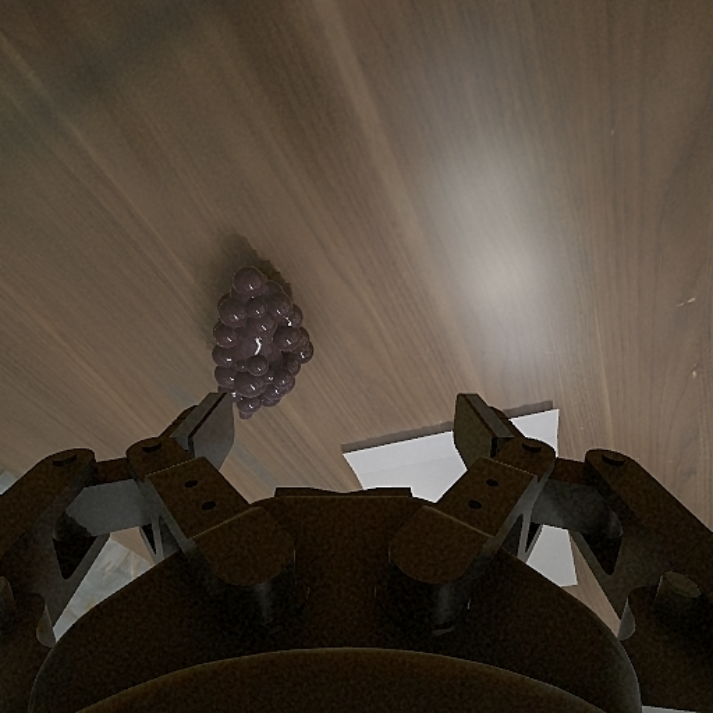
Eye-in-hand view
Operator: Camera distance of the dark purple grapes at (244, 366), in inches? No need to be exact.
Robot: 11 inches.
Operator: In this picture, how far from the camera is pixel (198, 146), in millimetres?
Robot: 249 millimetres.
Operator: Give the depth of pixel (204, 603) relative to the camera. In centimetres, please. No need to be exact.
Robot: 6 centimetres.
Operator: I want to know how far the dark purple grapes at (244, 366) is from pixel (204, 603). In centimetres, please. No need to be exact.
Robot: 23 centimetres.
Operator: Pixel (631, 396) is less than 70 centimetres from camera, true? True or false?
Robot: True.
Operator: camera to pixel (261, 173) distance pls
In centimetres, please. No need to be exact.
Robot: 26 centimetres.
